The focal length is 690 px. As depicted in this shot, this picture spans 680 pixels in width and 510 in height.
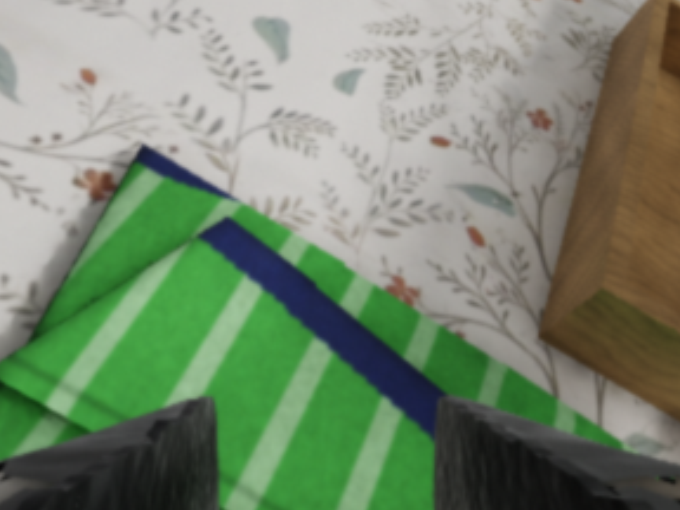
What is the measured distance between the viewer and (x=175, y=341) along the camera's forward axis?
0.626ft

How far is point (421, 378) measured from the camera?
0.698 ft

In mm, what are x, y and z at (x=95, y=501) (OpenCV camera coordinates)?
(-15, 15, 42)

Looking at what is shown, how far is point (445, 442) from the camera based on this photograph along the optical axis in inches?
3.06

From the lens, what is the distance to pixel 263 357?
0.197 m

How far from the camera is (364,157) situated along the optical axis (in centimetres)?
27.9

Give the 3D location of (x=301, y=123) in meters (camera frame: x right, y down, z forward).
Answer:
(-0.016, -0.055, 0.277)

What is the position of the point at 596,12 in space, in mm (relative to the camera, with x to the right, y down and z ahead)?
(155, -148, 410)

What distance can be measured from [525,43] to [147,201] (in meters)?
0.240

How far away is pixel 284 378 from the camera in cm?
19.6

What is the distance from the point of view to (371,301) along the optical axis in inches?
8.98

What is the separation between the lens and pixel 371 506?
7.29 inches

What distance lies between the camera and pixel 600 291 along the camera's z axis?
0.754 ft
